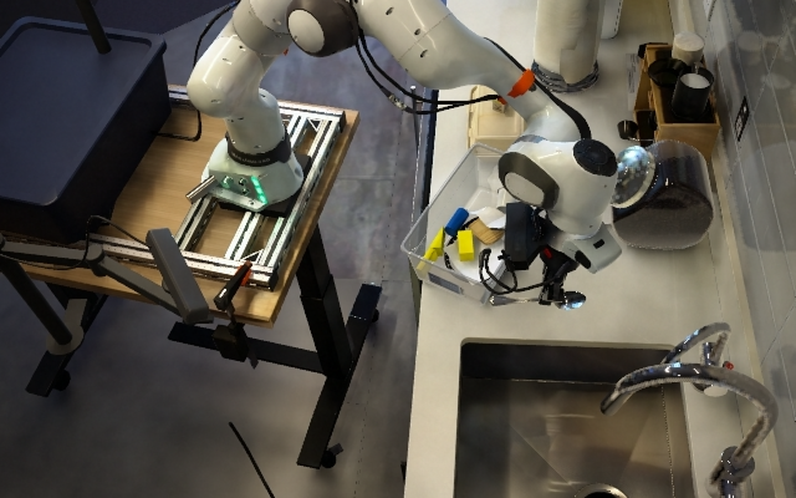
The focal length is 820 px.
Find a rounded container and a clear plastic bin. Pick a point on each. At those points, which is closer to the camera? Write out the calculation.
Rounded container: pixel (679, 171), depth ≈ 157.1 cm
Clear plastic bin: pixel (480, 168), depth ≈ 180.5 cm
Depths: 157.1 < 180.5
Answer: rounded container
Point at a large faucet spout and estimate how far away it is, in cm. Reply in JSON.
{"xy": [628, 381], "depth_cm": 117.1}
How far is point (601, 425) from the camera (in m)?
1.65
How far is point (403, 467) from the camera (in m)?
1.57
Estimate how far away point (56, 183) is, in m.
1.66
